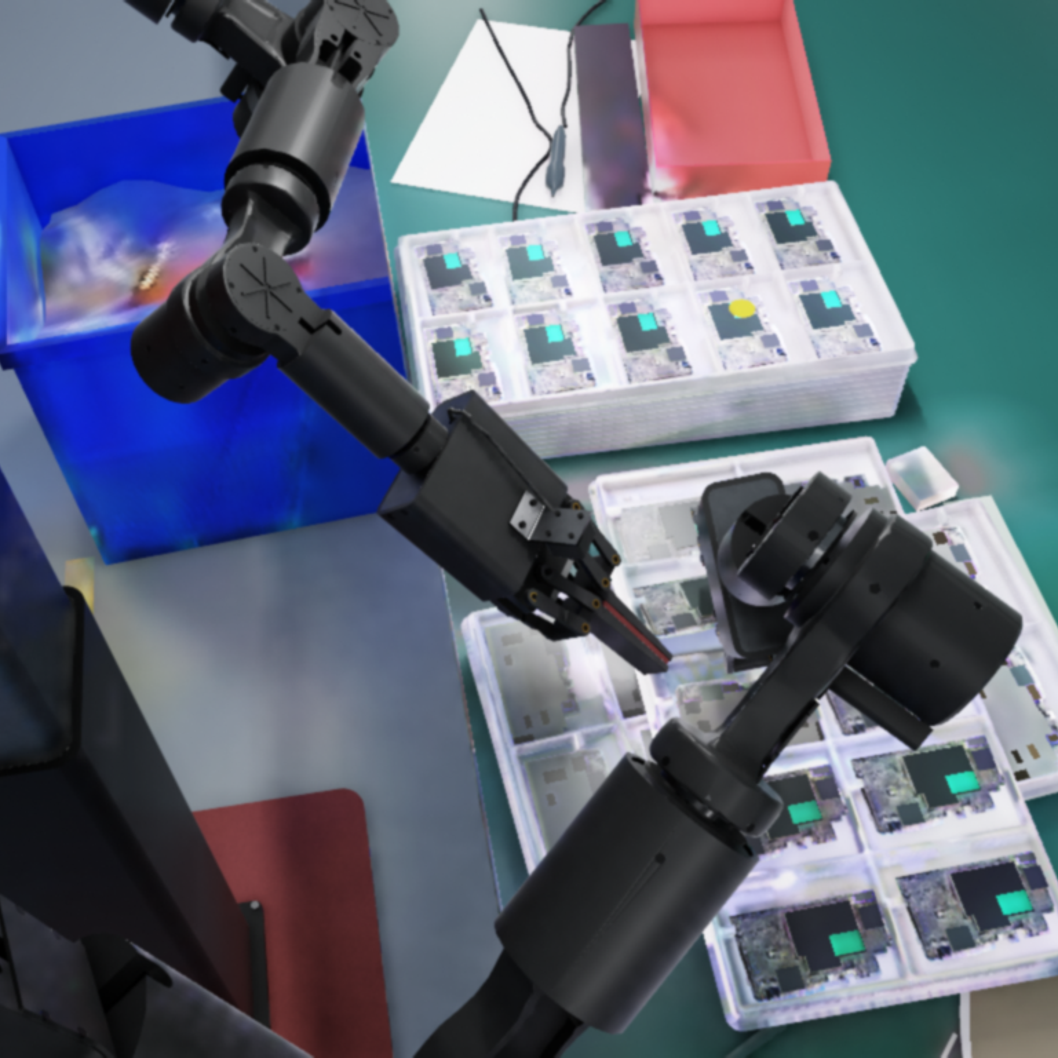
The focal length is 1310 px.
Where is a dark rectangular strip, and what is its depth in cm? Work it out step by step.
Location: (612, 94)
Edge pixels: (578, 119), (640, 114)
Size in pixels = sqrt((640 - 578)^2 + (119 - 114)^2) = 62 px
True size: about 6.4 cm
Distance = focal length * true size / size in pixels = 1310 * 6.4 / 62 = 135.2 cm
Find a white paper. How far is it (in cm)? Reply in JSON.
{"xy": [452, 152], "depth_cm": 135.4}
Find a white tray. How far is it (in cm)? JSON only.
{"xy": [883, 861], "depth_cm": 83.5}
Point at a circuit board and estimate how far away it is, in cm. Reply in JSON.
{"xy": [630, 252], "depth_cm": 115.1}
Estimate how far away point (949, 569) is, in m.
0.53
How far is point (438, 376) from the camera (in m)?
1.07
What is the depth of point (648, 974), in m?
0.54
